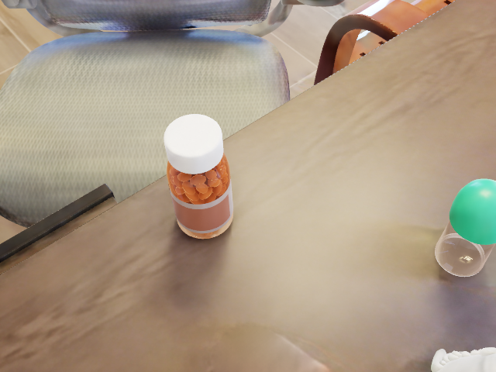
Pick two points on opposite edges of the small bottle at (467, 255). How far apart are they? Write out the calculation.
Real span ≈ 3.6 cm
Edge pixels: (438, 241), (484, 263)
Span in pixels = √((484 − 438)² + (263 − 241)²) = 51 px
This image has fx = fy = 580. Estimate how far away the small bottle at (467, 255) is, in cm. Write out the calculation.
Depth = focal length × real span ÷ span in pixels = 580 × 3.6 ÷ 51 = 40.9 cm
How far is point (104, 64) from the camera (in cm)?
104.5
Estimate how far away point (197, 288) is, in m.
0.436
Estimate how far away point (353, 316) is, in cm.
41.9
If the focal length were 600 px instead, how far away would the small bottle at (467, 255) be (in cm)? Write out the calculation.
Depth = focal length × real span ÷ span in pixels = 600 × 3.6 ÷ 51 = 42.4 cm
